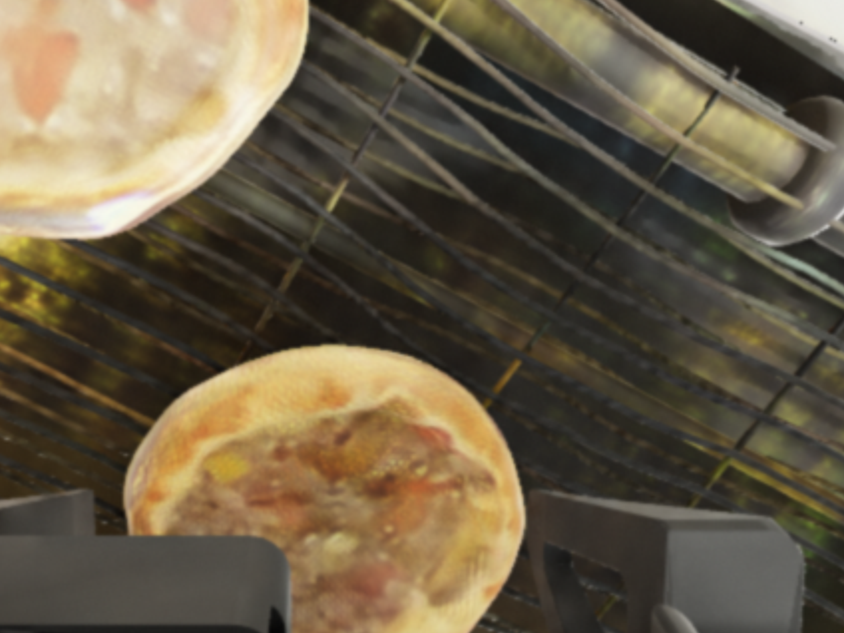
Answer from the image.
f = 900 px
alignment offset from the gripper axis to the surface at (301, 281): 4mm to the left and 40mm up.
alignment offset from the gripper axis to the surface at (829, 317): 163mm to the right and 26mm up.
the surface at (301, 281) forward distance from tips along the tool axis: 70mm.
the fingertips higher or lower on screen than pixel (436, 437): Lower.
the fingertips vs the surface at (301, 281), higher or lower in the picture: Lower.
